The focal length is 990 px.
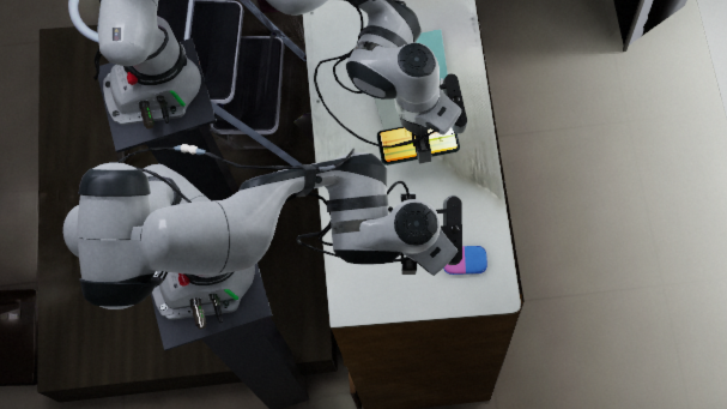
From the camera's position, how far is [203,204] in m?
1.465

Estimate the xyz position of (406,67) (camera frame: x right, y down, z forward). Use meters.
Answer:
(0.078, -0.248, 1.797)

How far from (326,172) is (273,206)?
11.8 centimetres

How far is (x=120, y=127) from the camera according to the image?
227.0 centimetres

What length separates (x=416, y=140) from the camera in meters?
2.014

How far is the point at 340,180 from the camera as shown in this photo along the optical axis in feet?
5.220

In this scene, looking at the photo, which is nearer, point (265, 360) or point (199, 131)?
point (199, 131)

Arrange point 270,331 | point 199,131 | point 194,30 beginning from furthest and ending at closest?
point 194,30, point 270,331, point 199,131

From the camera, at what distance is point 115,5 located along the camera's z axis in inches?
75.99

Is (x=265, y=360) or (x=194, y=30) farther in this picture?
(x=194, y=30)

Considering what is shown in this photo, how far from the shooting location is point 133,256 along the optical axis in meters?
1.453

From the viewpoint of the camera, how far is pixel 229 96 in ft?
9.798

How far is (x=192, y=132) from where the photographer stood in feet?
7.823

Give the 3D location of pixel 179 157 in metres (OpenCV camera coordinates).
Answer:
(-0.462, -0.117, 2.482)

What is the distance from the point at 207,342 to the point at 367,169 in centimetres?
88.4

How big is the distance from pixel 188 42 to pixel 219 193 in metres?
0.544

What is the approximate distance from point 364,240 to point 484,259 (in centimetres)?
58.2

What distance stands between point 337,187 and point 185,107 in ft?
2.568

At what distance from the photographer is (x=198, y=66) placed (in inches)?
91.07

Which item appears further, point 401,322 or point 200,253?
point 401,322

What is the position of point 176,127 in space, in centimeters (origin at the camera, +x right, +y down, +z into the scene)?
(-42.6, -17.5, 226.1)

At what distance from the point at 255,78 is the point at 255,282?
4.235 feet

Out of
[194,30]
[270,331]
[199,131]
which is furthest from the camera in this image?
[194,30]
